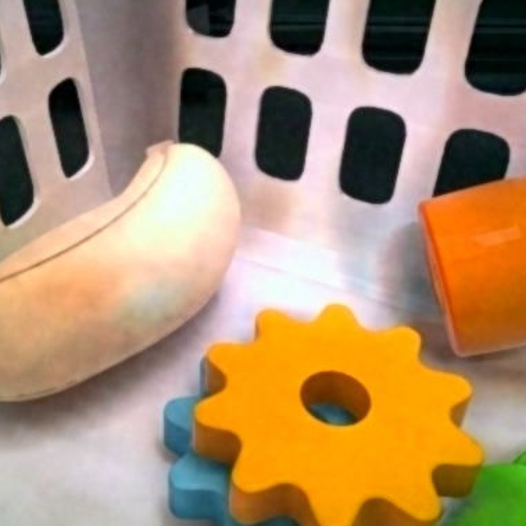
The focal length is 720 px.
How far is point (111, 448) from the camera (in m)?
0.147
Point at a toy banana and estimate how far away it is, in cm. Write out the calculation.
Position in the image: (96, 260)
Edges: (52, 229), (144, 348)
Size in the image = sqrt((144 - 52)^2 + (348 - 229)^2) = 150 px
Physical size: about 3.2 cm
Depth = focal length * physical size / size in the image = 720 * 3.2 / 150 = 15.4 cm
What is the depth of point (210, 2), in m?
0.307
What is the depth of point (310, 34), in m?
0.321
